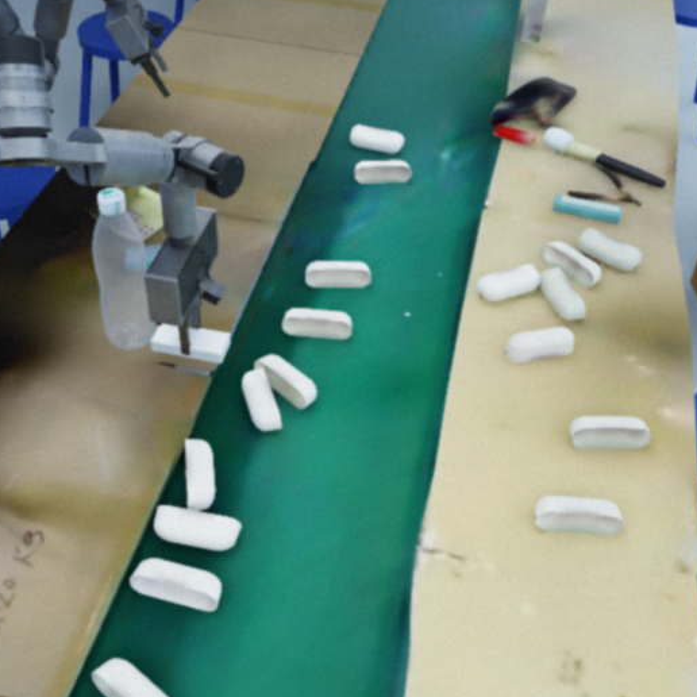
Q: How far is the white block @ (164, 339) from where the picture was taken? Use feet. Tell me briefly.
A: 4.3 ft.
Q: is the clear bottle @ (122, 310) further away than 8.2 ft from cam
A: nope
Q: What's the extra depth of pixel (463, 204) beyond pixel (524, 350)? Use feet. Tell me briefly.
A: 1.1 ft, approximately.
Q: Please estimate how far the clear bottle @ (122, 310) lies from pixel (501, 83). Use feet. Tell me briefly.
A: roughly 3.8 ft
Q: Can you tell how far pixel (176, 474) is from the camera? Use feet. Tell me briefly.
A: Roughly 4.1 ft from the viewpoint.
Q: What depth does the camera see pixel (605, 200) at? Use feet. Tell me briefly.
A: The depth is 5.7 ft.
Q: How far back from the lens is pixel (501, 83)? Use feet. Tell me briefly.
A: Roughly 6.9 ft from the viewpoint.
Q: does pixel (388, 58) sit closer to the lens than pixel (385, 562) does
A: nope
